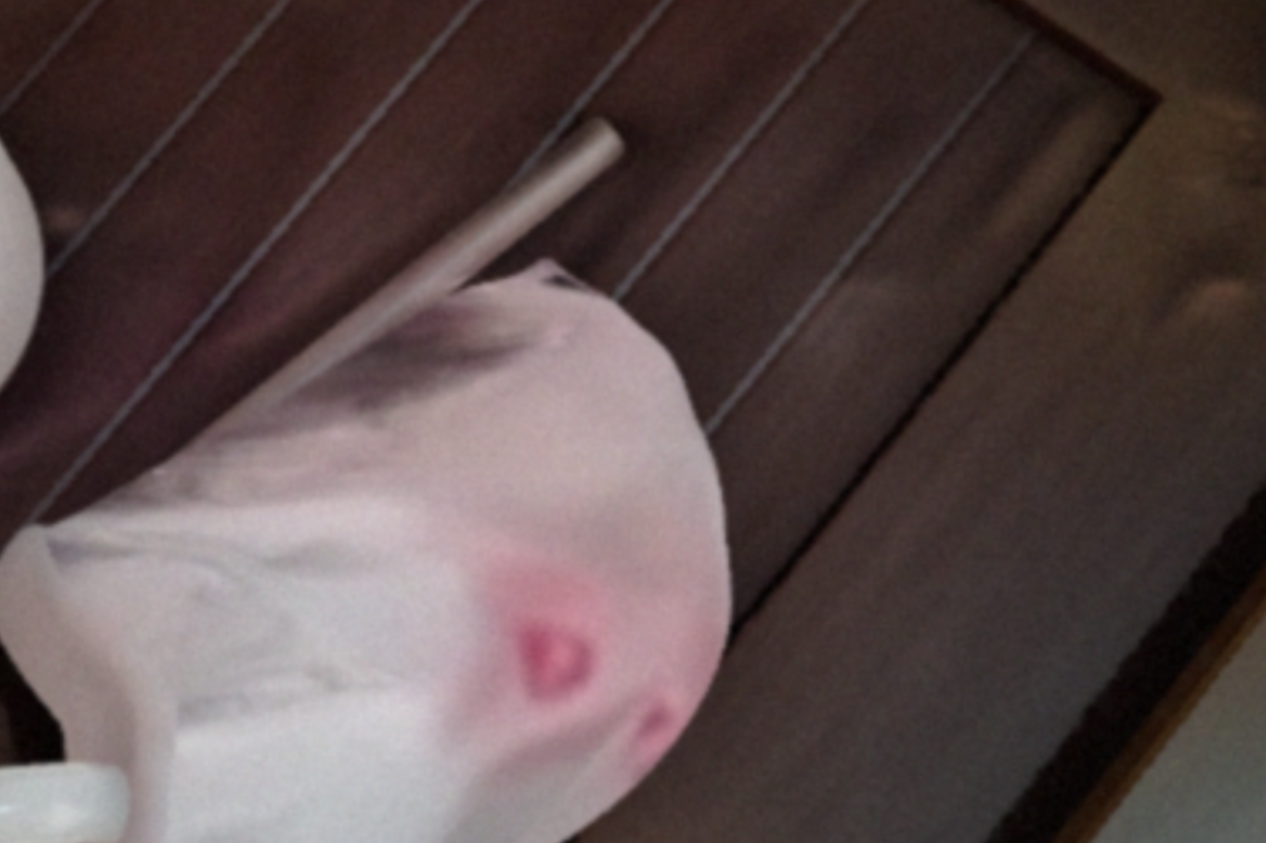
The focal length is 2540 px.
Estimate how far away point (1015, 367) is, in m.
0.445
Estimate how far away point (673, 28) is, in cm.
47.1
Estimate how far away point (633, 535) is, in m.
0.406
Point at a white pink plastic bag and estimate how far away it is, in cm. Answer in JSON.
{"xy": [431, 733], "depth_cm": 35.9}
